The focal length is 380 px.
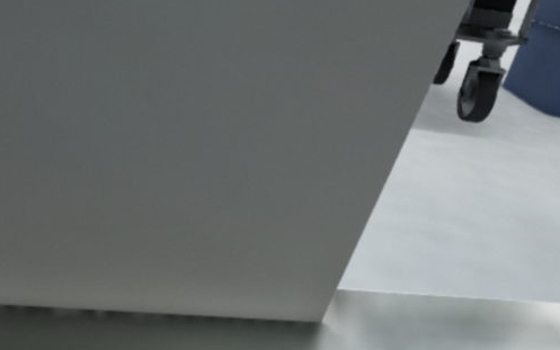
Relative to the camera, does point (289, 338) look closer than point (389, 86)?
No

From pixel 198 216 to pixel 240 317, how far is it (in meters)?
0.111

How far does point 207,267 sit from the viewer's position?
0.181 m

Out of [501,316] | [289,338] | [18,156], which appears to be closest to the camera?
[18,156]

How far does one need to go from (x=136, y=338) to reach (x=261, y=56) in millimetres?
188

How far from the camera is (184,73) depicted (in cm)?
10.0

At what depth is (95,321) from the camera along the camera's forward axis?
0.225 meters

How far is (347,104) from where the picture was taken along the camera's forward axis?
10.3 centimetres

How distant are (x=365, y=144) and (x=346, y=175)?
15mm

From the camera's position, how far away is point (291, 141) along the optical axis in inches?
4.54

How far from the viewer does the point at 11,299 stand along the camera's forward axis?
224mm

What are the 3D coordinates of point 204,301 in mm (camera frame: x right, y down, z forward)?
(-42, 71, 213)

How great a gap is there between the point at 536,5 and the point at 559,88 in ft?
1.412

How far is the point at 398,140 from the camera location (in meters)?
0.112

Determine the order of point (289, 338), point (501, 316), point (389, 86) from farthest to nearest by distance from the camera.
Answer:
point (501, 316) > point (289, 338) > point (389, 86)

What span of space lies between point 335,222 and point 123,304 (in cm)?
14.6

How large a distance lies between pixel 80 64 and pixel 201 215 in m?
0.067

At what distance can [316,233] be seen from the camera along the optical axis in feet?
0.505

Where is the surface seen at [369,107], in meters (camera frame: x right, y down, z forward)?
(0.025, -0.018, 0.104)

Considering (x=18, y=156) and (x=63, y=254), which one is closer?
(x=18, y=156)

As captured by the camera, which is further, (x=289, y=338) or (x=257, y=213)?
(x=289, y=338)

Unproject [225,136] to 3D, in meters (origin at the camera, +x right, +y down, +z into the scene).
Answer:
(-0.016, -0.011, 0.116)

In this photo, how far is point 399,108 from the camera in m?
0.103
